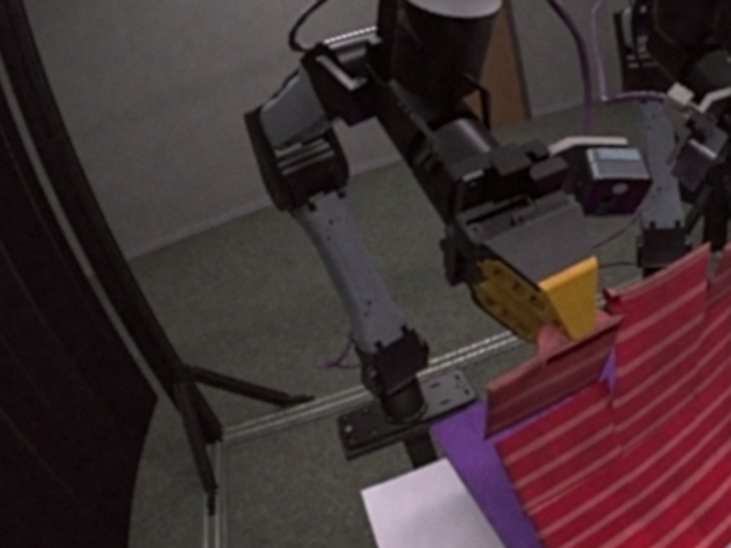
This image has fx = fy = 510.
Tell me how far it is between point (466, 57) and point (579, 286). In cm, please.
=> 13.7 cm
Okay, the shirt at (663, 501) versus point (466, 57): which one's closer to the camera?
=> point (466, 57)
Can you tell if point (689, 409) is closer to the camera than point (193, 471)?
=> yes
Of point (468, 189) and point (46, 409), which sits deeper in the scene?
=> point (46, 409)
how far away is the shirt at (663, 501) from point (469, 177)
In cm, please.
=> 31.8 cm
Can you estimate how far point (46, 409) is from point (689, 409)? In cm, please.
=> 153.2 cm
Depth of point (469, 177) from the viewer? In cm, please.
=> 24.1 cm
